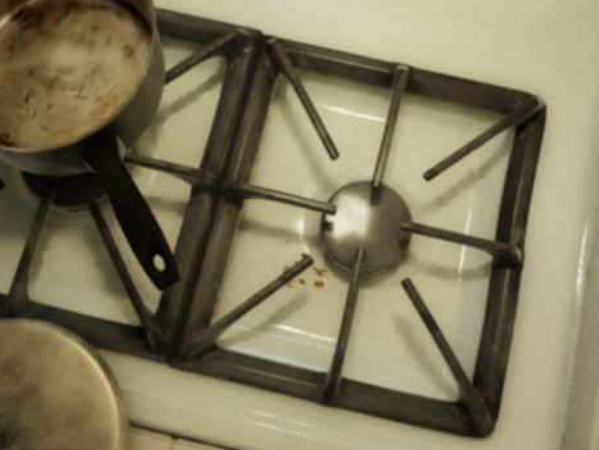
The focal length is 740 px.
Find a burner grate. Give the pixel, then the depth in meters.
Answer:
(165, 327), 0.522 meters

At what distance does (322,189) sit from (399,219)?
7.0 cm

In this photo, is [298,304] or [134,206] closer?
[134,206]

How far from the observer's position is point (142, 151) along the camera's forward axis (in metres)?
0.585

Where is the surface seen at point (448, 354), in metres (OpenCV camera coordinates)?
(0.101, 0.087, 0.498)

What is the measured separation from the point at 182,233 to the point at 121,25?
0.536 ft

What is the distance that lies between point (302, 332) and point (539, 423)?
7.08 inches

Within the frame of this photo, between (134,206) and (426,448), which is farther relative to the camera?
(426,448)

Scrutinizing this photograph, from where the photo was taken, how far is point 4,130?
53.3 centimetres

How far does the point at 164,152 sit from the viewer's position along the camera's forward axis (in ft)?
1.944

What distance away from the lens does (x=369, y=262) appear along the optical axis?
54.2cm

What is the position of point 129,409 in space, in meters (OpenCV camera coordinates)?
(-0.117, 0.127, 0.511)

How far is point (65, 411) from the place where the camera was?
487mm

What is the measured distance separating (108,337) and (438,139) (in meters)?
0.296

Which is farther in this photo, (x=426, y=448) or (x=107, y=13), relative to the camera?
(x=107, y=13)

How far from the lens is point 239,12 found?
1.942 feet

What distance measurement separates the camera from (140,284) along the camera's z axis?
1.857 ft

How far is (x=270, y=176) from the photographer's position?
1.929ft
